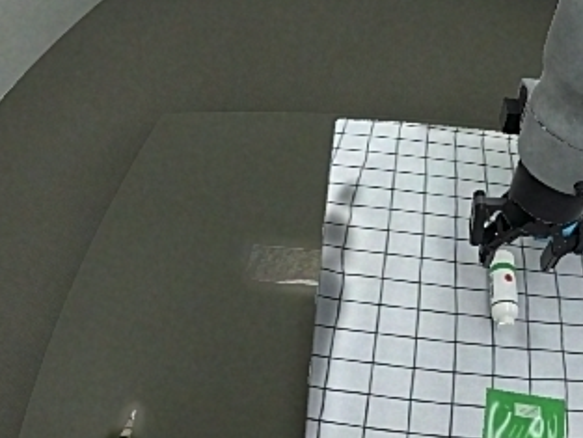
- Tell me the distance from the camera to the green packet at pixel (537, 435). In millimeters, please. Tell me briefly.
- The green packet at pixel (537, 435) sits about 368 mm away.
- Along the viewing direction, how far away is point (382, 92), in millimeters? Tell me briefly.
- Roughly 1966 mm.
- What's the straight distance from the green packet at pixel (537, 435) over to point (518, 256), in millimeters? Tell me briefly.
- roughly 242 mm
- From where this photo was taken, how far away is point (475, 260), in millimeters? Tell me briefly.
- That's 525 mm.
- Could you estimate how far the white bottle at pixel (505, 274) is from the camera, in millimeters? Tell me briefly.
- The white bottle at pixel (505, 274) sits about 468 mm away.
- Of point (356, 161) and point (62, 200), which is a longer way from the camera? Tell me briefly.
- Point (62, 200) is further away.
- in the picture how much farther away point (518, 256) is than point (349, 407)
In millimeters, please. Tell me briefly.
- Approximately 86 mm.
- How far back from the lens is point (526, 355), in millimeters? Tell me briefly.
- Close to 433 mm.
